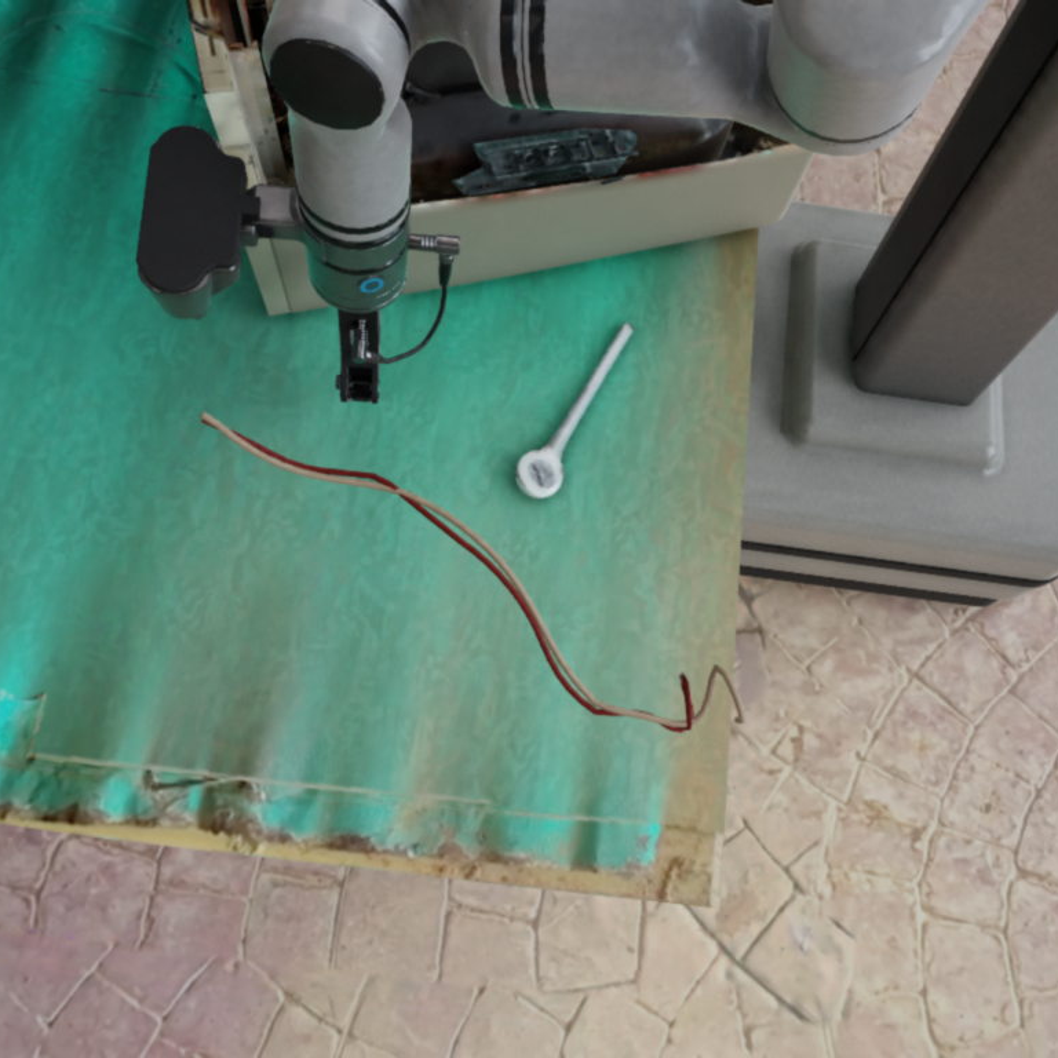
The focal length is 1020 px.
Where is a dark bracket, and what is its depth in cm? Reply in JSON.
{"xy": [606, 156], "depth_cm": 72.7}
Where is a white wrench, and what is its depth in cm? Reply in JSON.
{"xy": [531, 477], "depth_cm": 75.2}
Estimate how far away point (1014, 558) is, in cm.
131.9
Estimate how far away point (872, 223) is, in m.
1.432
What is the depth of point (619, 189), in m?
0.750
